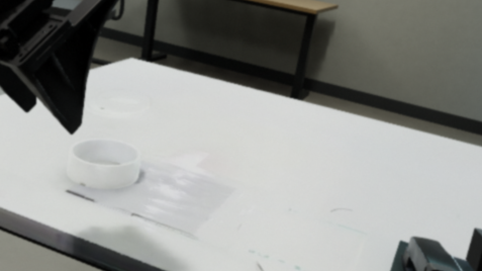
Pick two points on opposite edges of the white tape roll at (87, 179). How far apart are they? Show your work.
Actual size ≈ 9.4 cm
Opposite edges: (68, 159), (139, 168)
Apparent size = √((139 - 68)² + (168 - 159)²) = 72 px
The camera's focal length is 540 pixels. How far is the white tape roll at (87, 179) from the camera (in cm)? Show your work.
Distance from the camera = focal length · actual size / apparent size = 540 · 9.4 / 72 = 70.5 cm
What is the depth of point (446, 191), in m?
0.882
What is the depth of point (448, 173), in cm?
96.4
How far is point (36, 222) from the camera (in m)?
0.609
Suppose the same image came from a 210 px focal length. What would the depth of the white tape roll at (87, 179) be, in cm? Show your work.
Distance from the camera = focal length · actual size / apparent size = 210 · 9.4 / 72 = 27.4 cm
